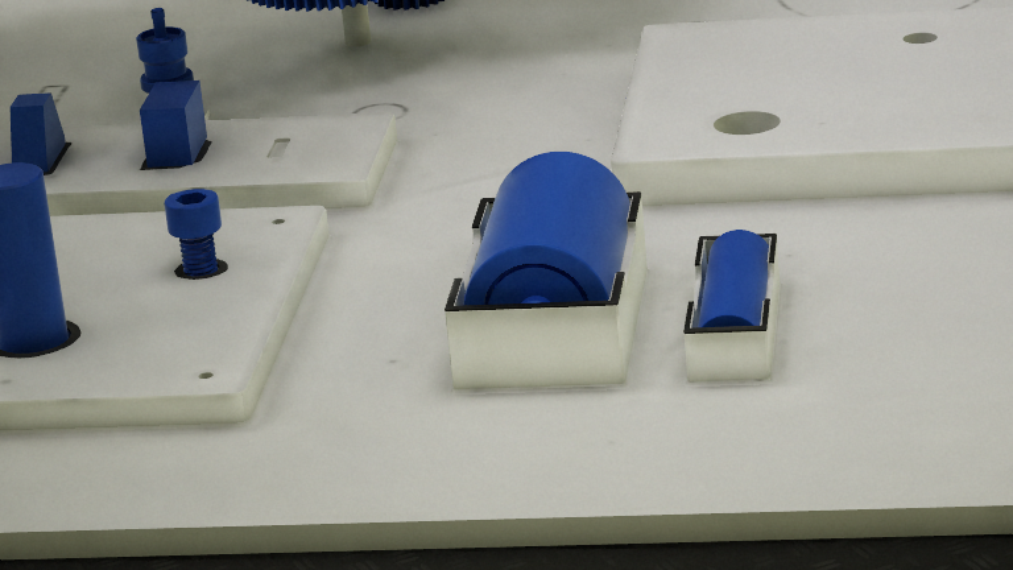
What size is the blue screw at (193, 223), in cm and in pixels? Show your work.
Actual size ≈ 2.0 cm
Edges: (190, 190), (200, 275)
Size in pixels = √((200 − 190)² + (275 − 190)²) = 86 px
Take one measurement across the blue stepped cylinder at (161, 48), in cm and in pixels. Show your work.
Actual size ≈ 1.3 cm
Edges: (138, 53), (187, 44)
Size in pixels = √((187 − 138)² + (53 − 44)²) = 50 px
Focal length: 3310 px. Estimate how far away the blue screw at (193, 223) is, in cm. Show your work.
Distance from the camera = focal length × actual size ÷ size in pixels = 3310 × 2.0 ÷ 86 = 77.0 cm
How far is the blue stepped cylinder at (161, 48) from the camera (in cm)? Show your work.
Distance from the camera = focal length × actual size ÷ size in pixels = 3310 × 1.3 ÷ 50 = 86.1 cm
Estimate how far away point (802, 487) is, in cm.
67.5
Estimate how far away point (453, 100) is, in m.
0.910
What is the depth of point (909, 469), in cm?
67.8
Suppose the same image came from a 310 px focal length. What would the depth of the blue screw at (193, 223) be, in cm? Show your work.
Distance from the camera = focal length × actual size ÷ size in pixels = 310 × 2.0 ÷ 86 = 7.2 cm
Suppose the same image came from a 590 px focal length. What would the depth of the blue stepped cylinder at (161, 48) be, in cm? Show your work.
Distance from the camera = focal length × actual size ÷ size in pixels = 590 × 1.3 ÷ 50 = 15.3 cm
